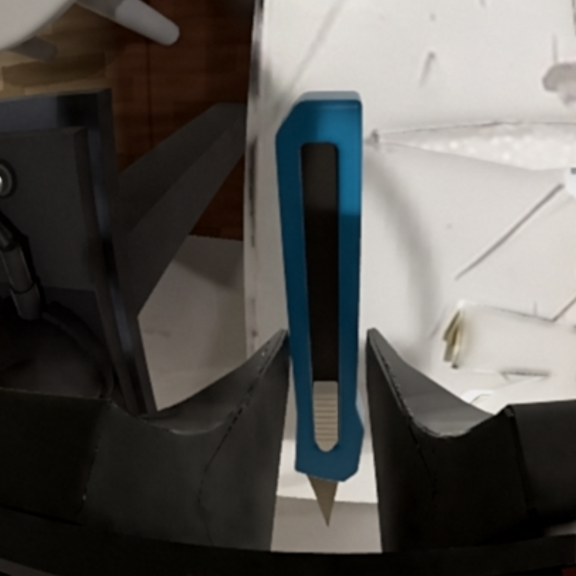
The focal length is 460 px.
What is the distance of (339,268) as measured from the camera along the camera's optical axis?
0.391 ft

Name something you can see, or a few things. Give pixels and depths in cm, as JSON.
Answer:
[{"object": "blue utility knife", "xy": [329, 234], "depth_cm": 11.7}]

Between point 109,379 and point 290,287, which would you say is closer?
point 290,287

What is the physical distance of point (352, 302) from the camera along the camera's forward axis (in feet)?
0.41

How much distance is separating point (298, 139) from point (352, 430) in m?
0.10

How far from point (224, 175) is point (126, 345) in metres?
0.30

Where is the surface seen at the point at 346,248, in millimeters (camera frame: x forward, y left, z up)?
(114, -15, 10)

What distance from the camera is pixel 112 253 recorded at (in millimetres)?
178

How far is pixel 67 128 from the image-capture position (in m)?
0.15

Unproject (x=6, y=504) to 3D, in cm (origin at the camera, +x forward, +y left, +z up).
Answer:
(3.1, 2.4, -1.8)

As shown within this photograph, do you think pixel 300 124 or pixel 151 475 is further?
pixel 300 124

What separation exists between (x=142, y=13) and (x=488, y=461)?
0.53 meters

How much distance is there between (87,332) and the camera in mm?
184

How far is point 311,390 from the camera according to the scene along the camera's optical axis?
5.81 inches

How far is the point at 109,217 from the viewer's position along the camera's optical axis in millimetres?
170

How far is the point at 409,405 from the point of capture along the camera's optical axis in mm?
80

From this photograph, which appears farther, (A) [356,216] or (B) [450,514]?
(A) [356,216]

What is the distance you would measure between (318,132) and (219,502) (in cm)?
7.7
